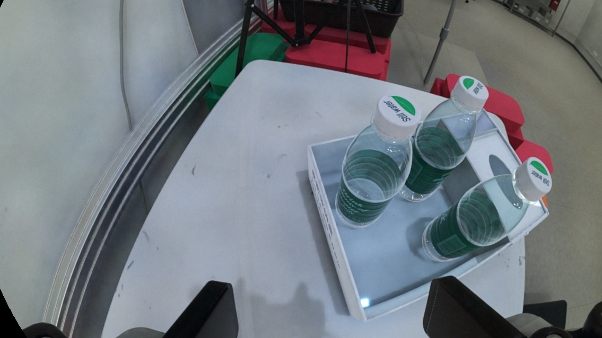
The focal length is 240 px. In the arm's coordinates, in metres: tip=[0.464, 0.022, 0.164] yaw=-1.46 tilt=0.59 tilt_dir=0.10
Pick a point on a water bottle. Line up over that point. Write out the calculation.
Water bottle: at (359, 193)
Going straight down, the gripper lands at: (318, 296)
Error right in the picture ~ 0.034 m
Error up in the picture ~ 0.088 m
Picture right, in the arm's axes = (cos(yaw), sin(yaw)) = (cos(-1.46), sin(-1.46)) = (0.111, -0.994)
Picture up, in the arm's axes = (-sin(yaw), cos(yaw)) = (0.994, 0.111)
Move = error right * picture right + error up * picture up = 0.034 * (0.111, -0.994) + 0.088 * (0.994, 0.111) = (0.091, -0.024) m
New position = tip + move = (0.464, 0.022) + (0.091, -0.024) = (0.555, -0.002) m
Distance to move = sqrt(0.091**2 + (-0.024)**2) = 0.094 m
Lined up to begin with (within 0.02 m)? 0.094 >= 0.02, so no
